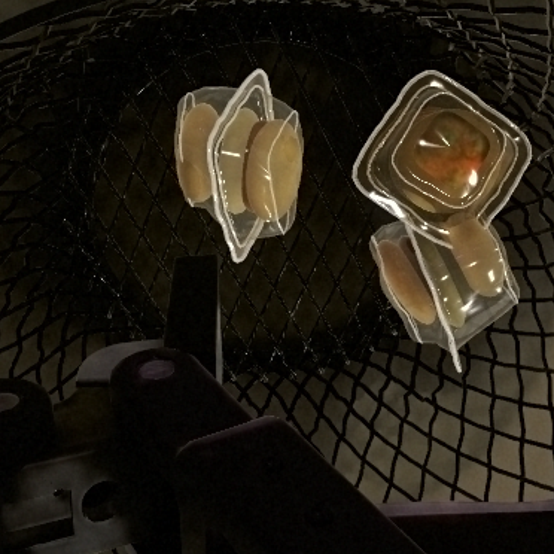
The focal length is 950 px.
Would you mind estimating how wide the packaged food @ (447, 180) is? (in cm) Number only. 4.0
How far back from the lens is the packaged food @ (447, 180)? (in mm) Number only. 234
